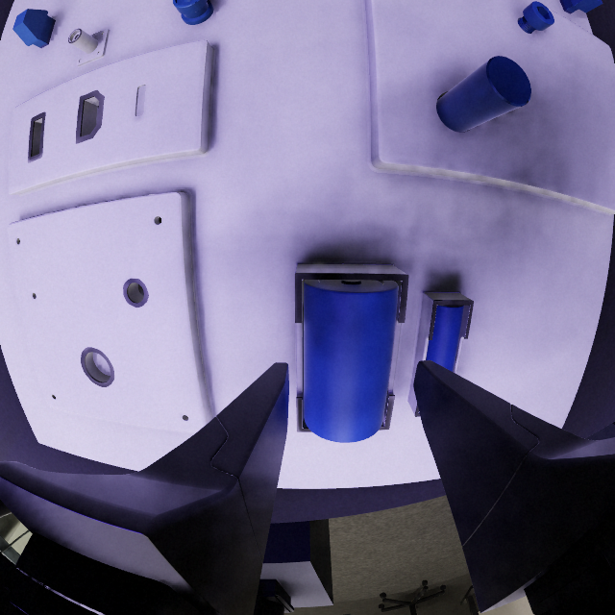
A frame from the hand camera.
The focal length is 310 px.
What distance is the large blue cylinder located at [331, 328] from the camera at in inches? around 3.8 inches
What distance is the thin blue rod located at [445, 326] from the camera at in inches? around 4.5 inches
What distance is pixel [204, 219] from the camera at in inches? around 4.6 inches
What distance is pixel [520, 343] from the camera at in inches? around 5.2 inches
What distance is pixel [232, 485] from the camera at in inches? around 1.5 inches
What distance is pixel [264, 361] from the camera at in inches? around 5.3 inches
need distance pixel [101, 47] to the large blue cylinder located at [331, 328]
Give it in inches. around 6.6 inches
